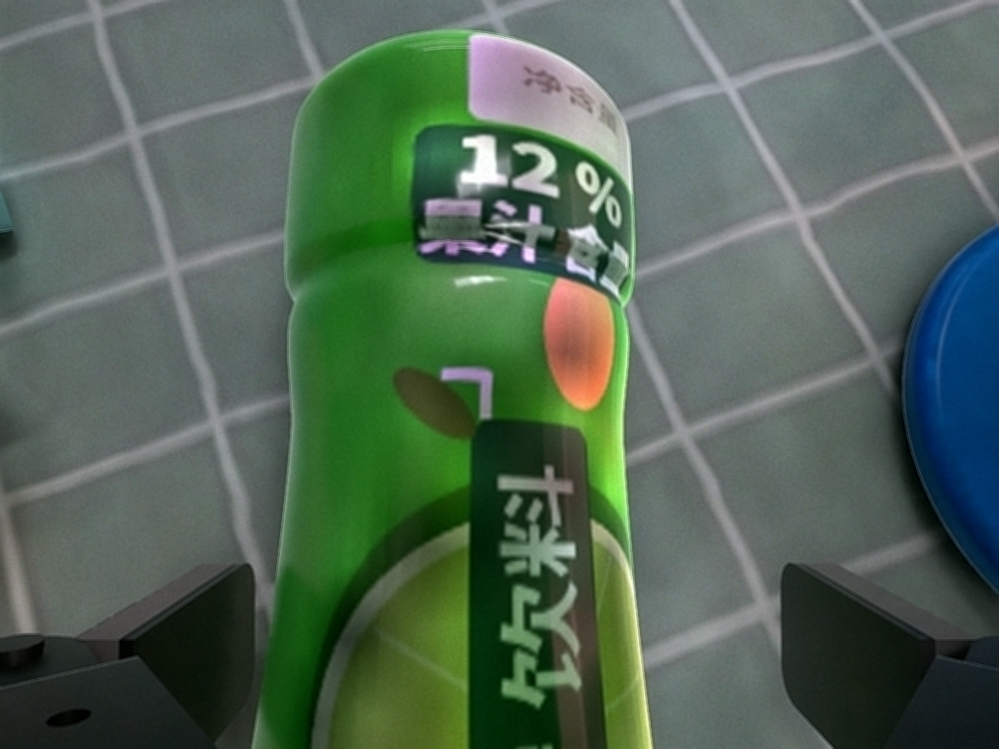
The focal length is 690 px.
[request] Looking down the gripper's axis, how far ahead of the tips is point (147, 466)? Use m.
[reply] roughly 0.032 m
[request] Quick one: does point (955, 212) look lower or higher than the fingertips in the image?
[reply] higher
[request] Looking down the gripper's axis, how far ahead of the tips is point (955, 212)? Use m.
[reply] roughly 0.052 m
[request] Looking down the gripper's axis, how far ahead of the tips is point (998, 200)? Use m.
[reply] roughly 0.053 m
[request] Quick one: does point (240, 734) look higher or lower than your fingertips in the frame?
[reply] lower
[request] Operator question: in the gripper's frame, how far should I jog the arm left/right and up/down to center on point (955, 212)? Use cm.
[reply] 11.0 cm right and 8.2 cm up
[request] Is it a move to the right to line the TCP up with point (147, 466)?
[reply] no
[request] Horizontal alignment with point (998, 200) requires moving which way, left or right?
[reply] right
